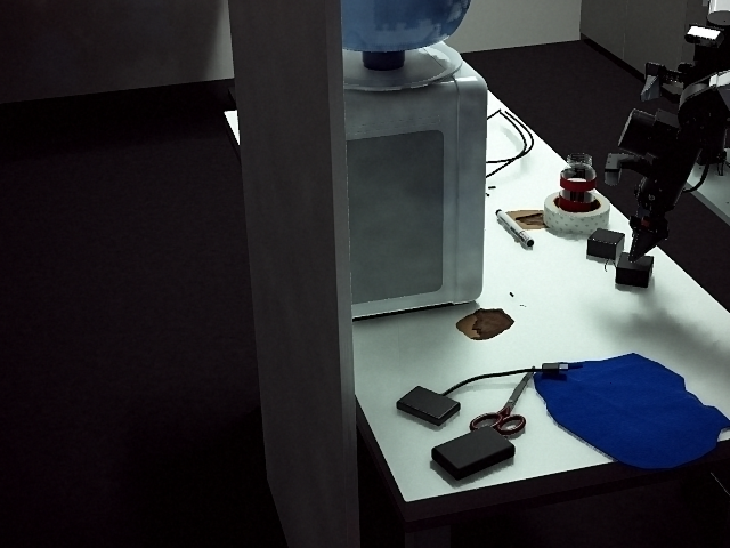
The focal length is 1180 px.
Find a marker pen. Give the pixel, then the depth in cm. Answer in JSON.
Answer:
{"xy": [514, 230], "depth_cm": 203.3}

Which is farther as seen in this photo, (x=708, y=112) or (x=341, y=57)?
(x=708, y=112)

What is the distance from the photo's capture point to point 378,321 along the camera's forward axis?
1799 mm

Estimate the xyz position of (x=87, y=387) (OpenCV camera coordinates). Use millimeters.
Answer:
(-710, 290, 3014)

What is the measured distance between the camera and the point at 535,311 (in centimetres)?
181.4

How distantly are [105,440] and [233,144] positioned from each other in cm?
80.2

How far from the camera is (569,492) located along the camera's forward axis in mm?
1486

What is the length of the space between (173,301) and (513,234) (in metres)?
1.578

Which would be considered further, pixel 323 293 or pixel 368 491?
pixel 368 491

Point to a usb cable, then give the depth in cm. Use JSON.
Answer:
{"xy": [549, 367], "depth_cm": 162.8}

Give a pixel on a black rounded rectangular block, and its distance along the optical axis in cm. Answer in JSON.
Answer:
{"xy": [476, 453], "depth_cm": 147.1}

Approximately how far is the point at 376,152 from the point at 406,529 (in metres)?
0.529

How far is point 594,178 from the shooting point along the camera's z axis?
6.643ft

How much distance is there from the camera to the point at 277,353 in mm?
2185

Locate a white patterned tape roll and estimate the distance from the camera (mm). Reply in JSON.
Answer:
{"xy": [564, 224], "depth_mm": 2037}

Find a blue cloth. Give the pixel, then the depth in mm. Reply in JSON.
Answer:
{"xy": [614, 408], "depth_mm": 1563}

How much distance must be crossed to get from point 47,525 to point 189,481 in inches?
12.72

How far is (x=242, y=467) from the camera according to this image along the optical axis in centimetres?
270.6

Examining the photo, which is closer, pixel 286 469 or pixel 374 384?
pixel 374 384

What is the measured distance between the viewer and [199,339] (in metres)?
3.207

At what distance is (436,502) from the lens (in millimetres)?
1436

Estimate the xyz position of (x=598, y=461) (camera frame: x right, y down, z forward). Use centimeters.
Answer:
(29.3, 23.6, 148.2)

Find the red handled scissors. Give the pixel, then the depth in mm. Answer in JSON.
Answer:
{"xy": [509, 403], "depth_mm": 1588}
